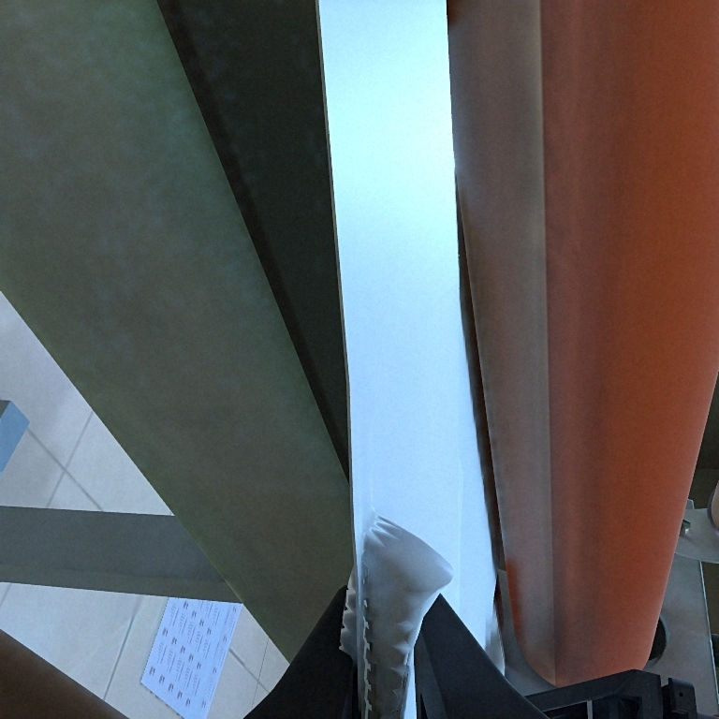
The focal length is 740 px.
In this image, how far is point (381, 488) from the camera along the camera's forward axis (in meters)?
0.086

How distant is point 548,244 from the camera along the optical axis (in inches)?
10.99

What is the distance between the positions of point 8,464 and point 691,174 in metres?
1.247

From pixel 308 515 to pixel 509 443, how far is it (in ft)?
0.778

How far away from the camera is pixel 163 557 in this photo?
862 mm

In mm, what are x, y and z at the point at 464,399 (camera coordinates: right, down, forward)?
(49, 19, 345)

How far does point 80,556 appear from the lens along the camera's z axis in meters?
0.887

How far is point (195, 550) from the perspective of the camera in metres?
0.859

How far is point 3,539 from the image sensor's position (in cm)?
92.8

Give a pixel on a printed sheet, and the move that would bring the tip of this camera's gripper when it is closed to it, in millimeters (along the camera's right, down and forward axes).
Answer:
(174, 658), offset (-451, 684, 1669)

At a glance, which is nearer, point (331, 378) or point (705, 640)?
point (331, 378)

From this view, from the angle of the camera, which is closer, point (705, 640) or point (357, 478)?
point (357, 478)

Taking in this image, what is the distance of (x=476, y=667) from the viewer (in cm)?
7.8

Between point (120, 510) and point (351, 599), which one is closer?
point (351, 599)

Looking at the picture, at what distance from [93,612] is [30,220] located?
1.524 metres

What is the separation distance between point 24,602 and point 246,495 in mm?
1285

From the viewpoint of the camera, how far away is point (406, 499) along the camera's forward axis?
104 mm

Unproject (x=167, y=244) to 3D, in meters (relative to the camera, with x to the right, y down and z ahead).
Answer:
(-0.033, -0.019, 0.125)
